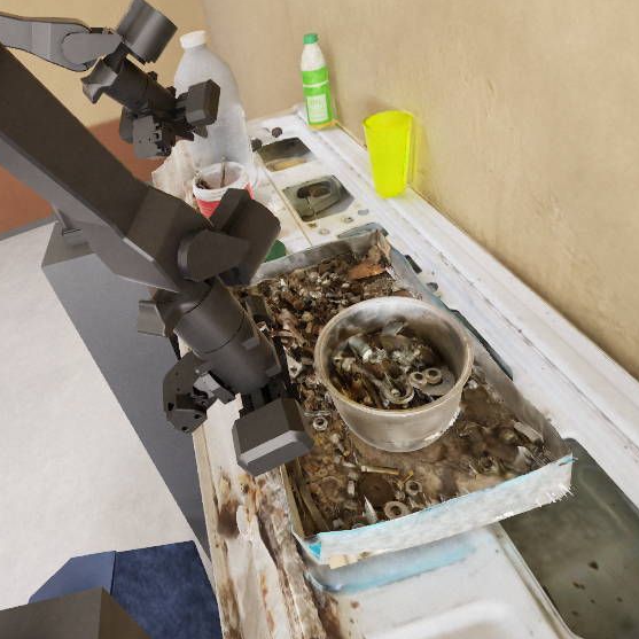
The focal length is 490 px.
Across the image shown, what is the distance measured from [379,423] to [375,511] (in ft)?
0.284

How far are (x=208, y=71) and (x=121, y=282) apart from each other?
0.394 metres

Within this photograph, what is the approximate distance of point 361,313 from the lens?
52.3cm

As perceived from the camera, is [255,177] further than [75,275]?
Yes

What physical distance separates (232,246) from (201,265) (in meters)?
0.037

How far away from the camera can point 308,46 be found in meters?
1.021

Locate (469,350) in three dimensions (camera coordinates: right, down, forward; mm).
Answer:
(125, 24, 461)

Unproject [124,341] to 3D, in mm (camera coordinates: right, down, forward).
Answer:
(-339, 36, 809)

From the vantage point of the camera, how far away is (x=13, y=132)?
0.199 metres

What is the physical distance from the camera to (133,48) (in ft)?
1.946

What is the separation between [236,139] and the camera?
0.885m

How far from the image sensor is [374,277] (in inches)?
28.25

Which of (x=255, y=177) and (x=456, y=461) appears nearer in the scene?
(x=456, y=461)

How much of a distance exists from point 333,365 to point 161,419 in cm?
57.7

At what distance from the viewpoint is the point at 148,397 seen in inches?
35.92

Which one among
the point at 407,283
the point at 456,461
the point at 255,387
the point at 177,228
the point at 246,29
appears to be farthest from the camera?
the point at 246,29

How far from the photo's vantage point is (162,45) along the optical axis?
61.2 centimetres
